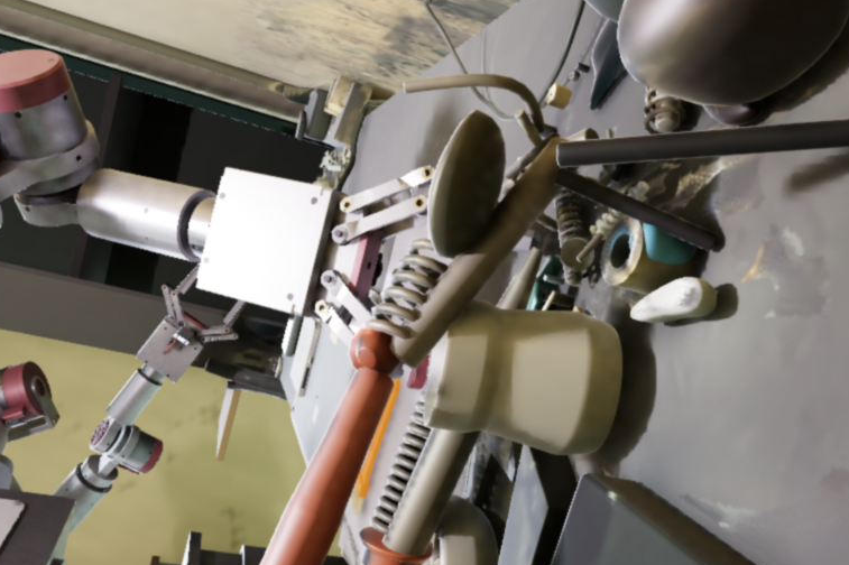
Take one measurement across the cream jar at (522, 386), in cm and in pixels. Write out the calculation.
True size ≈ 5.9 cm
Endpoints: (514, 441), (535, 310)
Apparent size = √((535 − 514)² + (441 − 310)²) = 133 px
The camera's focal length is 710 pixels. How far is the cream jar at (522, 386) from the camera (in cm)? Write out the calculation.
Distance from the camera = focal length × true size / apparent size = 710 × 5.9 / 133 = 31.5 cm
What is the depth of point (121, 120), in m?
1.468
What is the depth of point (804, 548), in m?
0.217
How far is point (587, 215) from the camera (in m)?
0.393
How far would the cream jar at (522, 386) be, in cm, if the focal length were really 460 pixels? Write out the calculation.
Distance from the camera = focal length × true size / apparent size = 460 × 5.9 / 133 = 20.4 cm
